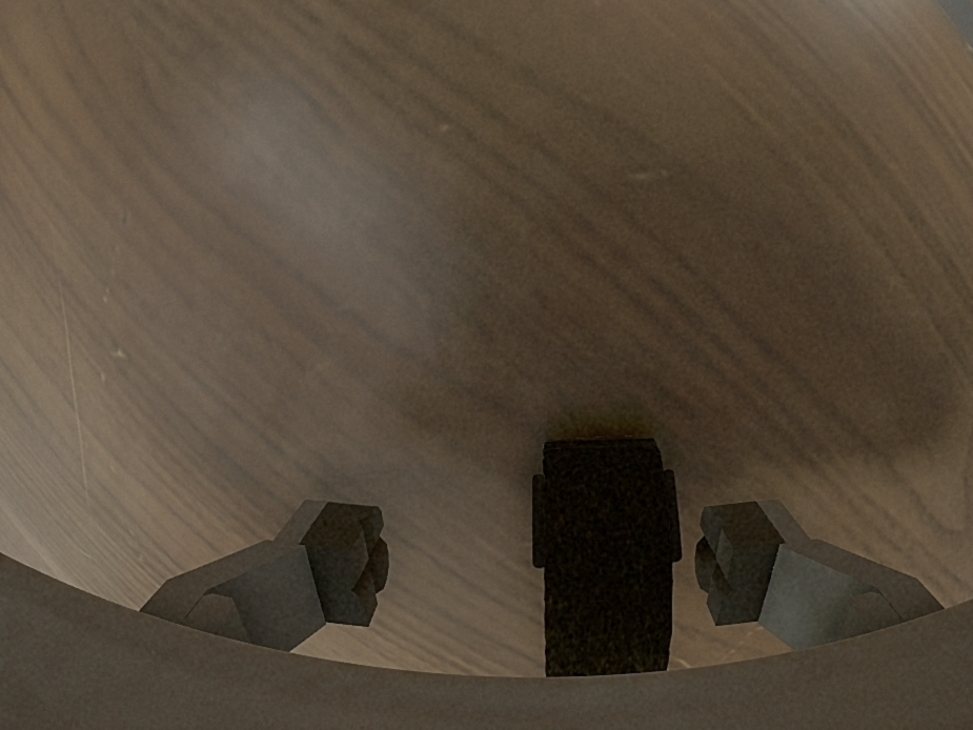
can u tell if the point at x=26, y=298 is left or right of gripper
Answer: The answer is left.
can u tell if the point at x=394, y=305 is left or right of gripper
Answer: The answer is left.
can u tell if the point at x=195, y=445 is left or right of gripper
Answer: The answer is left.
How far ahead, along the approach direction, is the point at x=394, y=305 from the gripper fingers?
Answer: Something like 2.4 cm.
